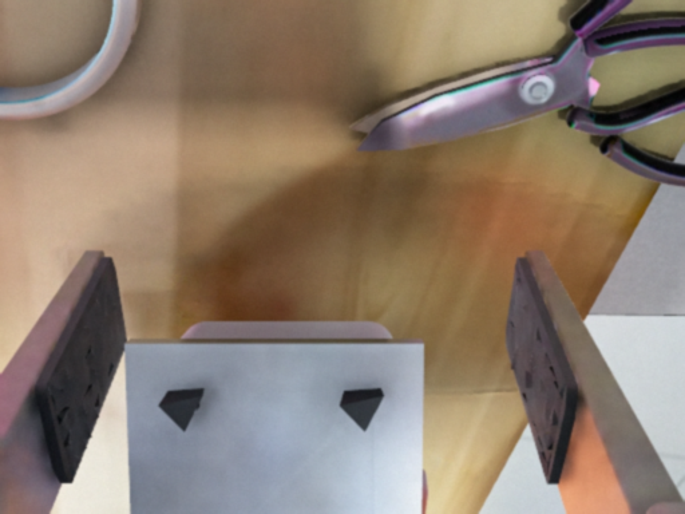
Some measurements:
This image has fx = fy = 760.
Input: To line the tool tip up with point (x=387, y=127), do you move up or down in the image?
Output: up
Input: To line the tool tip up with the white ring at (x=56, y=102), do you move up or down in the image?
Output: up
Input: To line the tool tip up with the purple-black scissors at (x=411, y=119), do you move up or down in the image?
Output: up
Input: To line the tool tip up with point (x=530, y=82), do you move up or down in the image?
Output: up
Input: To line the tool tip up with point (x=542, y=56), do you move up or down in the image?
Output: up
Input: Teleop check — nudging the hand 4 cm forward, would it still be short of the white ring at (x=56, y=102)?
Output: yes
Input: What's the distance from my viewpoint to the purple-black scissors at (x=411, y=119)?
Output: 23.3 cm
